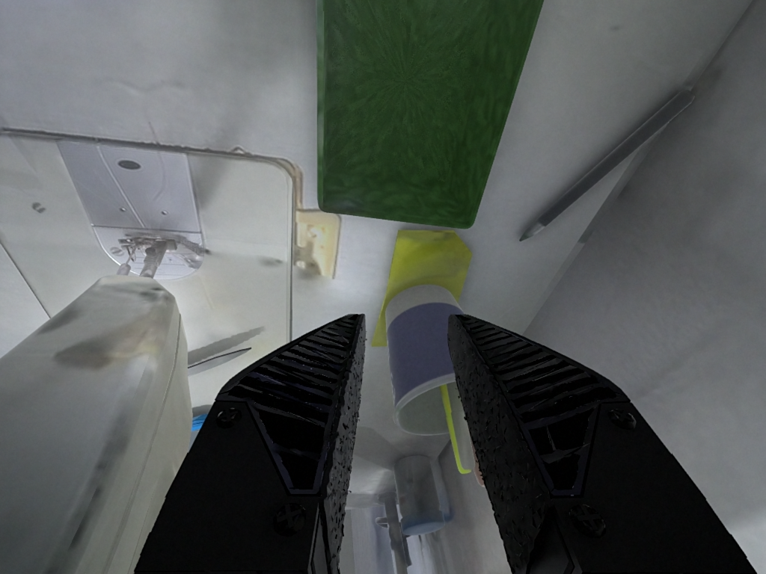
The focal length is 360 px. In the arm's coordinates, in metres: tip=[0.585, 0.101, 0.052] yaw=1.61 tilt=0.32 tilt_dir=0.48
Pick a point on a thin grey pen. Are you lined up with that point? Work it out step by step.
Thin grey pen: pixel (613, 157)
Spot straight below the gripper: (365, 154)
Gap right in the picture ≈ 0.163 m
Gap up in the picture ≈ -0.010 m
Picture right, in the arm's axes = (cos(yaw), sin(yaw)) = (cos(1.61), sin(1.61)) = (-0.039, 0.999)
Picture up, in the arm's axes = (-sin(yaw), cos(yaw)) = (-0.999, -0.039)
Move = gap right × picture right + gap up × picture up = 0.163 × (-0.039, 0.999) + (-0.010) × (-0.999, -0.039) = (0.004, 0.163) m
Target = tip + move = (0.585, 0.101) + (0.004, 0.163) = (0.589, 0.264) m
Length of the move = √(0.004² + 0.163²) = 0.163 m
Lined up (within 0.02 m)? 0.163 ≥ 0.02, so no
